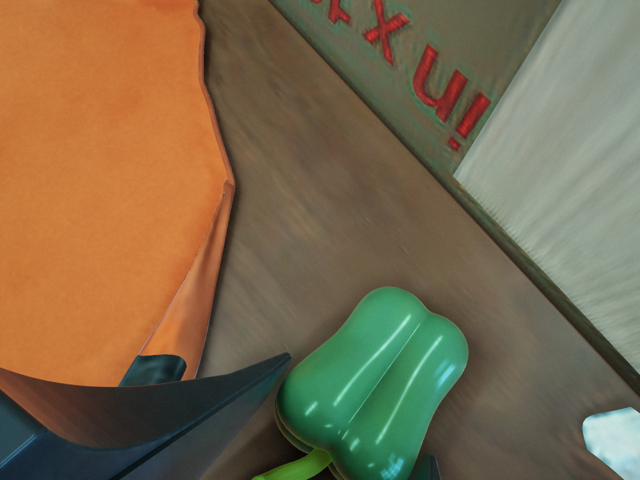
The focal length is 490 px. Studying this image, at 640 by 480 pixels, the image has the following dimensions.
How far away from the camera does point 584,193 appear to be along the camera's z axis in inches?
5.84

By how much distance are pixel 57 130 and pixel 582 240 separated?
21.1 centimetres

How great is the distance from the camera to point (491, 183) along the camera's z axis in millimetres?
181

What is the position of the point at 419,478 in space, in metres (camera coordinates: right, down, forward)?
(0.028, 0.067, 0.137)

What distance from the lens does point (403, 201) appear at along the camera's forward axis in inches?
7.81

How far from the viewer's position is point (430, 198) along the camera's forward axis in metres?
0.199

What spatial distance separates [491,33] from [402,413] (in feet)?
0.376

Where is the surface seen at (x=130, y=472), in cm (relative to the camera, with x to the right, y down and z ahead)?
(-3.0, 3.6, 7.6)

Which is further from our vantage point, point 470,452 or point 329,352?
point 470,452

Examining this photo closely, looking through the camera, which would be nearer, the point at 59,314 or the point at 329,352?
the point at 329,352

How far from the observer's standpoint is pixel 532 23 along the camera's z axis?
0.134 meters

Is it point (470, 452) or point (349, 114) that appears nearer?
point (470, 452)

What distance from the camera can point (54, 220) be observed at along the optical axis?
19.5cm

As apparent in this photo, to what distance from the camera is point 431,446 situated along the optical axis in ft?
0.542

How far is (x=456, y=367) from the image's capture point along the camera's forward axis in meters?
0.143

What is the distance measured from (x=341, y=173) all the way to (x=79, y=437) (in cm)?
15.7

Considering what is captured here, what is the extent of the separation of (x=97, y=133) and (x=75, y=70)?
0.036 m
